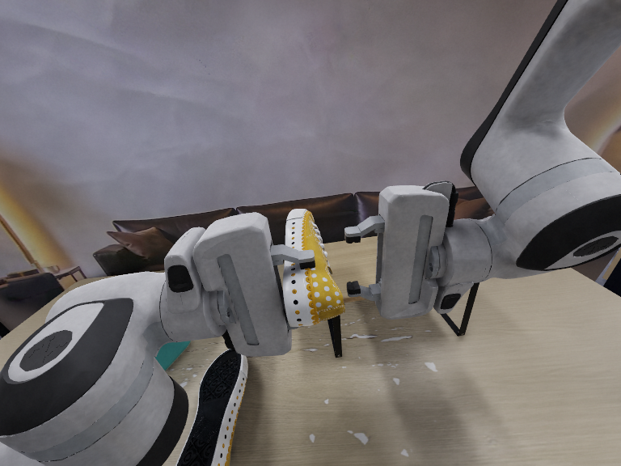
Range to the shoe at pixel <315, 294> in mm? Approximately 241 millimetres
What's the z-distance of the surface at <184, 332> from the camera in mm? Approximately 249 millimetres
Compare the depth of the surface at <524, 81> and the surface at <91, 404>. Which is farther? The surface at <524, 81>
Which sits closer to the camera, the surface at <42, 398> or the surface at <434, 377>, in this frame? The surface at <42, 398>
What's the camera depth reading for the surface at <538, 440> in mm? Approximately 346 millimetres
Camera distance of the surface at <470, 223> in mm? Approximately 297 millimetres
